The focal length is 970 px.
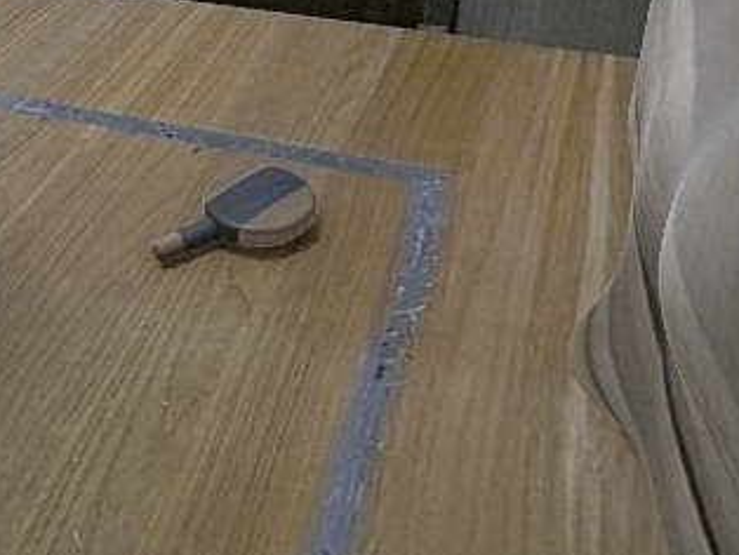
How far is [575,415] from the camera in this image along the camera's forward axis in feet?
1.679

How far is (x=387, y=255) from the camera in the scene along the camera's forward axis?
59.4cm

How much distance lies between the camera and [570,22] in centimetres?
212.9

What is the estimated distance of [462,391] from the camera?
1.694 feet

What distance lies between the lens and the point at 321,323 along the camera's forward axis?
21.43 inches

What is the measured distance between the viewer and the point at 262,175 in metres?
0.612

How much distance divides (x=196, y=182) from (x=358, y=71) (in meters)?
0.196

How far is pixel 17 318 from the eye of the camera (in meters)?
0.526

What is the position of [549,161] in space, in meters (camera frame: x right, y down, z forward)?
(0.119, -0.082, 0.684)

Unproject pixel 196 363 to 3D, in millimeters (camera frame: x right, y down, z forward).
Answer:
(-92, 44, 513)

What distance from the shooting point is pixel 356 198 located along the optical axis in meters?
0.635

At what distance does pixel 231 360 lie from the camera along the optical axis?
0.517m

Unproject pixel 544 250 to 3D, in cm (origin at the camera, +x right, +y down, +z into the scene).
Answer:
(10.1, -1.9, 60.9)
